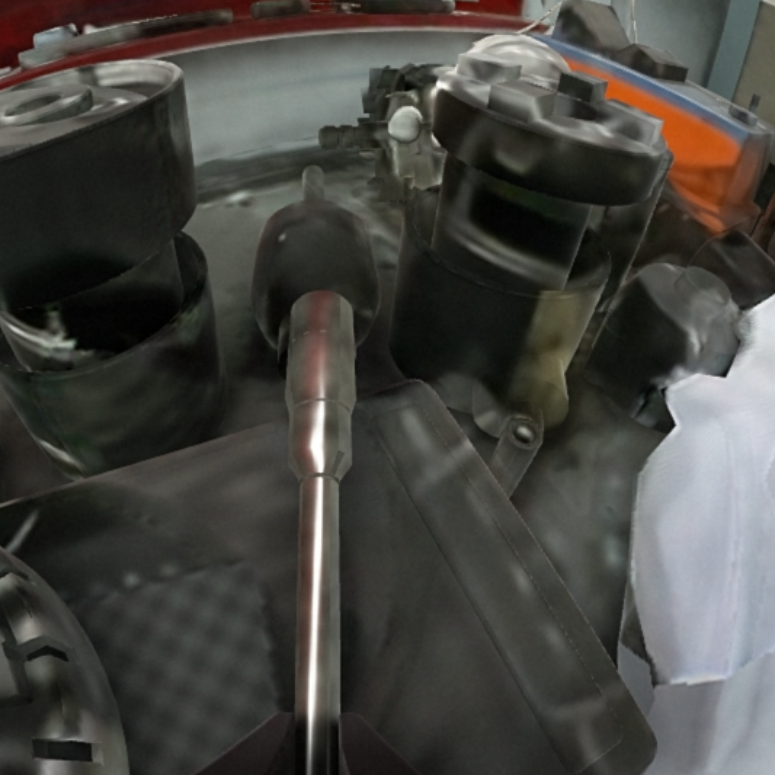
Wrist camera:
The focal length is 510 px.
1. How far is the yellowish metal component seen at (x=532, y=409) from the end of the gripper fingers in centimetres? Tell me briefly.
13.3 centimetres from the fingertips.
